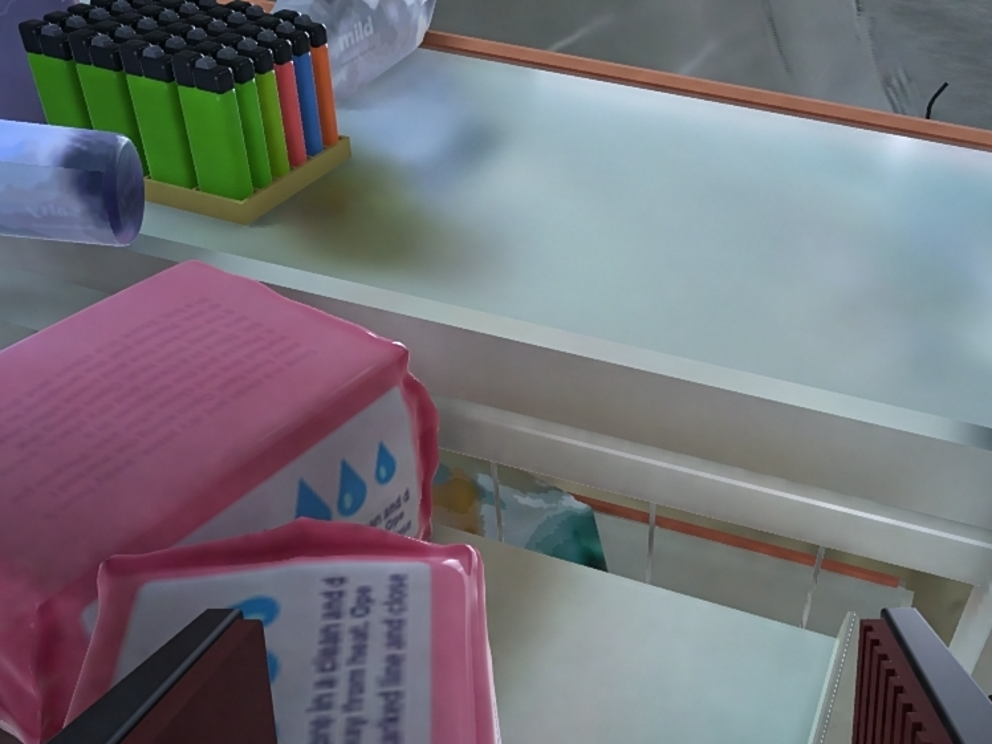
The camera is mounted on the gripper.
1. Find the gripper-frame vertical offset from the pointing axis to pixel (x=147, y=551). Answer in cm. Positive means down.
1.9
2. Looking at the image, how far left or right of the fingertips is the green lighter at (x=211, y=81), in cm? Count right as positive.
-14.9
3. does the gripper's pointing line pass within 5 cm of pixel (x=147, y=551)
no
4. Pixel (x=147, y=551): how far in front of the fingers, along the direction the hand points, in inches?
3.9
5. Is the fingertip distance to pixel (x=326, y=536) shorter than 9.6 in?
yes
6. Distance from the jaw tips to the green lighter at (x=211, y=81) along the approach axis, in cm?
27.7
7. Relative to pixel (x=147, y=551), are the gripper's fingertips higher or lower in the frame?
lower
